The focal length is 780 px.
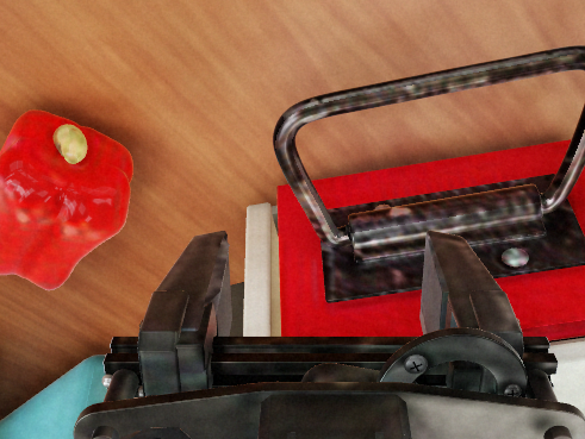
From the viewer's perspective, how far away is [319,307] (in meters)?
0.249

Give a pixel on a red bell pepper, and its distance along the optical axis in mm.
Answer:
(67,180), 255 mm

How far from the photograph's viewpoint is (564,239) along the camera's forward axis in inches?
9.80

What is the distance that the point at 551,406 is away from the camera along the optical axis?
152mm

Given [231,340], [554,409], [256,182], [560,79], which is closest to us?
[554,409]

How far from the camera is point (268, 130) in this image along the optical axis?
28.6 cm

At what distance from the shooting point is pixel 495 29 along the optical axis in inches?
10.30

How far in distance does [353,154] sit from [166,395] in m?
0.159

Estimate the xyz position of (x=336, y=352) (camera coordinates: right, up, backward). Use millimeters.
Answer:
(10, -30, -177)

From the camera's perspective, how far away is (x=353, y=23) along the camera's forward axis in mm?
259

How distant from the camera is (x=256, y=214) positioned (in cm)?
30.2

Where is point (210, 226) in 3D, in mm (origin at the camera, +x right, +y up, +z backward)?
(-33, -3, -316)

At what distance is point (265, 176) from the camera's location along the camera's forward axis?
30.0 cm

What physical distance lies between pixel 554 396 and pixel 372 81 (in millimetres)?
144

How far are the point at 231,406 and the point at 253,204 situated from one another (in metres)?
0.162

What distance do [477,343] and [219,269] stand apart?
66mm

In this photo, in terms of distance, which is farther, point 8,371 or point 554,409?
point 8,371

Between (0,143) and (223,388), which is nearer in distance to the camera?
(223,388)
